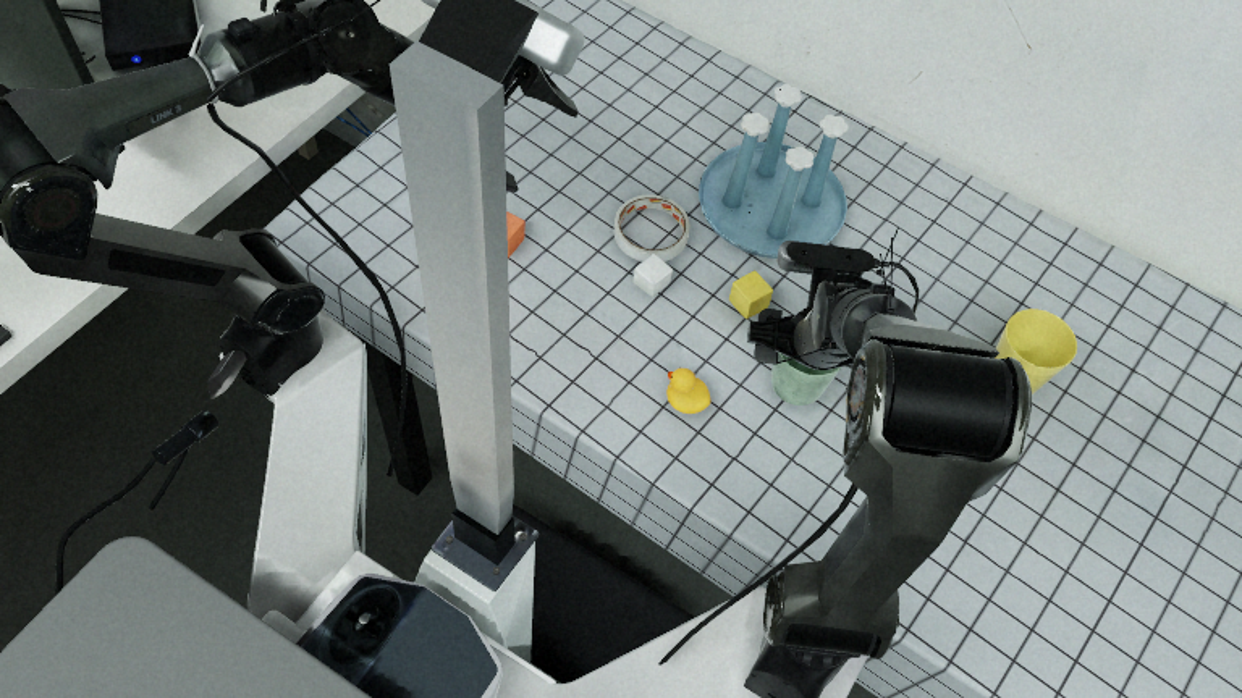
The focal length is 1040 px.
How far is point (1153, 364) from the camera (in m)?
1.194
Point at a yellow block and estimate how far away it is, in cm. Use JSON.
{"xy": [757, 298], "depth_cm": 116.7}
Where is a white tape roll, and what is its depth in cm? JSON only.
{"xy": [642, 199], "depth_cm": 125.5}
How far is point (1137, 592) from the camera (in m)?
1.043
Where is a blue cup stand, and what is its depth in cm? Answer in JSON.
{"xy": [739, 201], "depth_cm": 126.8}
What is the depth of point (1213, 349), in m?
1.211
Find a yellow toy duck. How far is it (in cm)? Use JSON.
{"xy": [694, 399], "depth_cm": 110.6}
